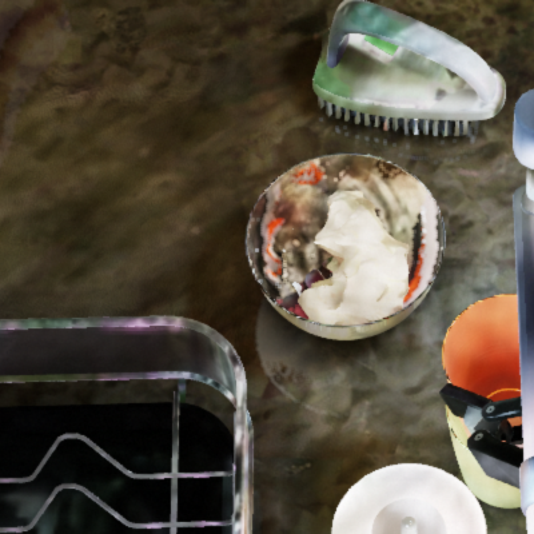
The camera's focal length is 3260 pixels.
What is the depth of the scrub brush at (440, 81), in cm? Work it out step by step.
Real size ≈ 12.1 cm
Edge pixels: (321, 52), (505, 98)
Size in the image = √((505 − 321)² + (98 − 52)²) = 190 px
Depth = focal length × real size ÷ size in the image = 3260 × 12.1 ÷ 190 = 207.6 cm
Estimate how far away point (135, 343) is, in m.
1.906
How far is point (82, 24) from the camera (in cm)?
213.0
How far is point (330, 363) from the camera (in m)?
2.004
